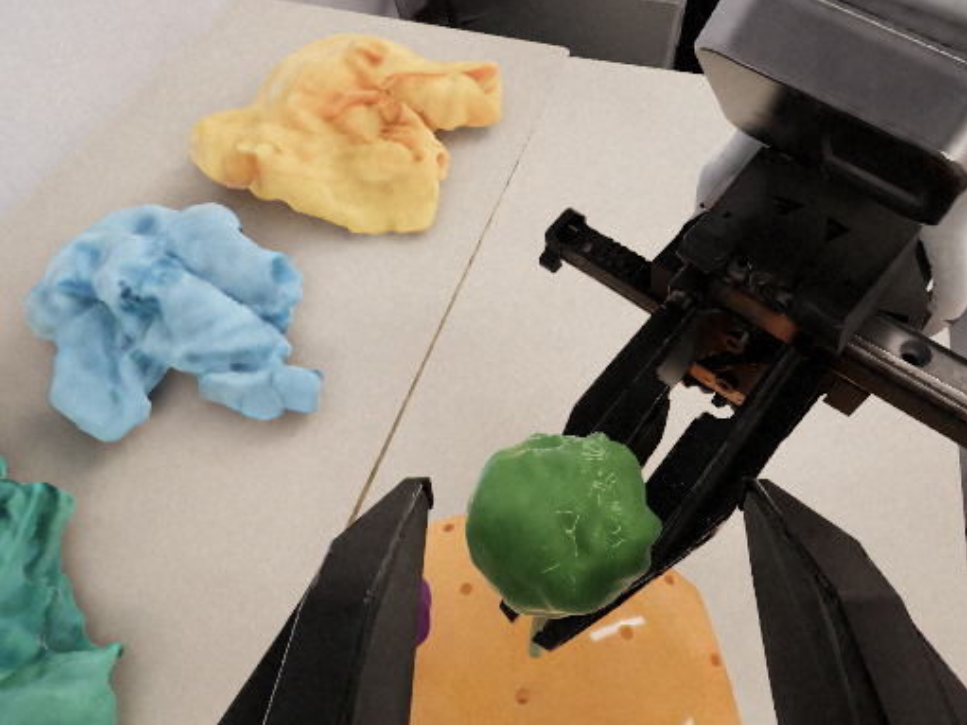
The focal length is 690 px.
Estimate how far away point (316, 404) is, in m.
0.505
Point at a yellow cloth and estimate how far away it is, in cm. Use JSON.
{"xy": [313, 150], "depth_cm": 60.9}
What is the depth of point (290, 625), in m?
0.076
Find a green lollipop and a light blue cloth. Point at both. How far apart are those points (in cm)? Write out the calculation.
Green lollipop: at (545, 498), depth ≈ 9.1 cm
Light blue cloth: at (97, 300), depth ≈ 52.3 cm
Gap across the image ≈ 34.3 cm
Depth gap = 52.3 − 9.1 = 43.2 cm
Distance = √(gap across the image² + depth gap²) = √(34.3² + 43.2²) = 55.2 cm
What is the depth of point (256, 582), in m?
0.448
